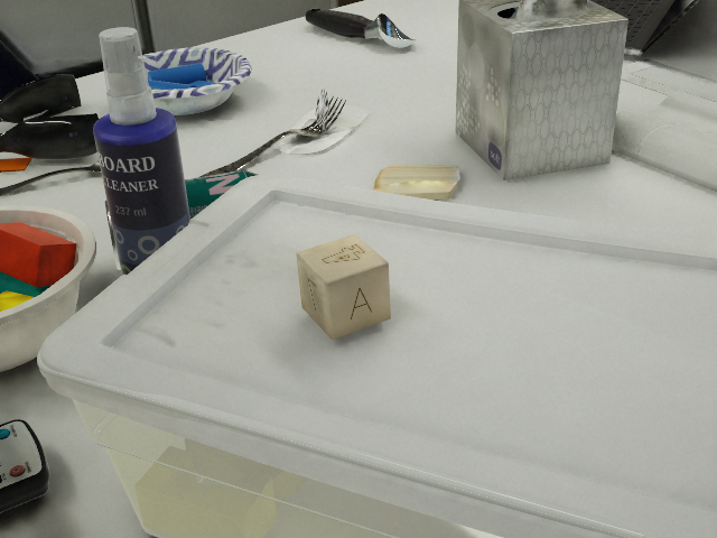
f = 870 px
Q1. Depth estimate for the spot at <16, 96>, please. Answer in centimetres. Format: JSON
A1. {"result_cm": 89.8}

Q2. Depth estimate for the spray bottle seen at <138, 107>, please. Answer in centimetres. Format: JSON
A2. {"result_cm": 51.8}

Q3. Depth estimate for the black handled utensil seen at <366, 26>, please. Answer in centimetres. Format: JSON
A3. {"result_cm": 110.7}

Q4. Depth estimate for the gray tissue box seen at <549, 63>, please. Answer in centimetres. Format: JSON
A4. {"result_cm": 71.4}

Q5. Depth estimate for the spot at <143, 243>, please. Answer in centimetres. Format: JSON
A5. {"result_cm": 55.1}

Q6. Depth estimate for the wooden cube seen at <328, 288>, please. Answer in centimetres. Format: JSON
A6. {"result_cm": 35.8}

Q7. How far away does the spot at <379, 26> sit from the point where this was shot? Answer in centimetres. Format: JSON
A7. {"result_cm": 108.7}

